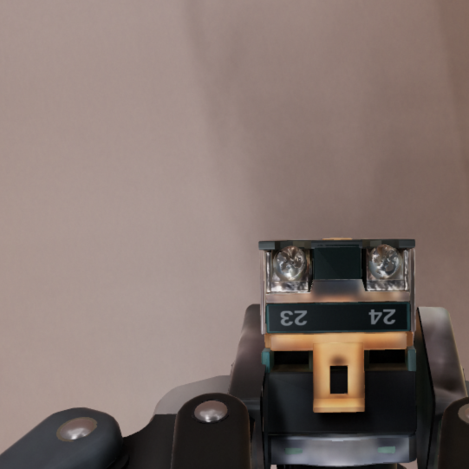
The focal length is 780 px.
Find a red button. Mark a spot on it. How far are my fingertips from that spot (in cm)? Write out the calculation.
Where the fingertips would meet: at (341, 339), depth ≈ 17.1 cm
Red button: at (351, 362), depth ≈ 14.2 cm
Forward = object depth − fingertip depth = 14.2 − 17.1 = -2.9 cm
Right of the fingertips ≈ 0.2 cm
Down from the fingertips ≈ 0.2 cm
Distance = √(forward² + right² + down²) = √((-2.9)² + 0.2² + 0.2²) = 2.9 cm
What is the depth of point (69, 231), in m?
0.29
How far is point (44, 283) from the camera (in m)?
0.29
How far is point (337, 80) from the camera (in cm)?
28.8
